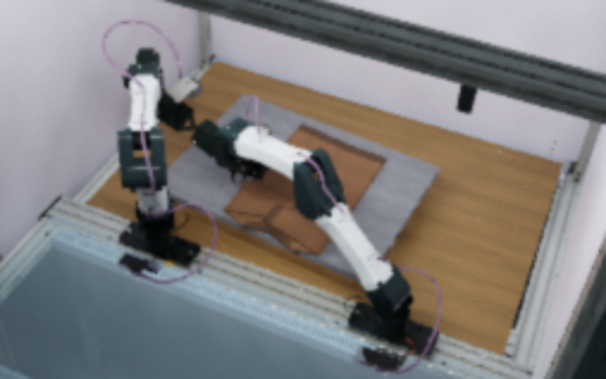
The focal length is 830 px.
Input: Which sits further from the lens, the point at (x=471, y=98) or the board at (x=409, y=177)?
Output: The board at (x=409, y=177)
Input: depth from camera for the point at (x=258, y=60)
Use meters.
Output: Roughly 2.60 m
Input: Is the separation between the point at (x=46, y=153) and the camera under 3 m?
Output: Yes
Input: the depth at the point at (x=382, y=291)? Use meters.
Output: Roughly 1.77 m
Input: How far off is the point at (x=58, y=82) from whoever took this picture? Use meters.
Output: Roughly 1.99 m
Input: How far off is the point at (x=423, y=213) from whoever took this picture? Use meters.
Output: Roughly 2.16 m
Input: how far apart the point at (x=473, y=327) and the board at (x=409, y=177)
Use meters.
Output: Roughly 0.43 m
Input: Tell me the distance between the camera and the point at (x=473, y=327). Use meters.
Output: Roughly 1.91 m
